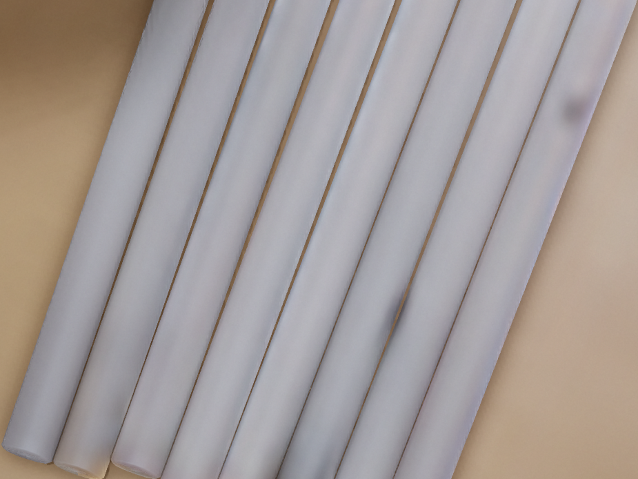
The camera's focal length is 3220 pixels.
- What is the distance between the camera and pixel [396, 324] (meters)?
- About 0.549 meters.
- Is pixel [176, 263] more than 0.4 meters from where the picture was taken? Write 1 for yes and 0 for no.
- 1
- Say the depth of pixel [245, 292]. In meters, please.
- About 0.546 meters.
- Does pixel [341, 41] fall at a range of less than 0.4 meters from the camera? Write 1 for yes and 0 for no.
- 0
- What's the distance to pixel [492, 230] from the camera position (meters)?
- About 0.553 meters.
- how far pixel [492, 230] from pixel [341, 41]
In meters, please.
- About 0.042 meters.
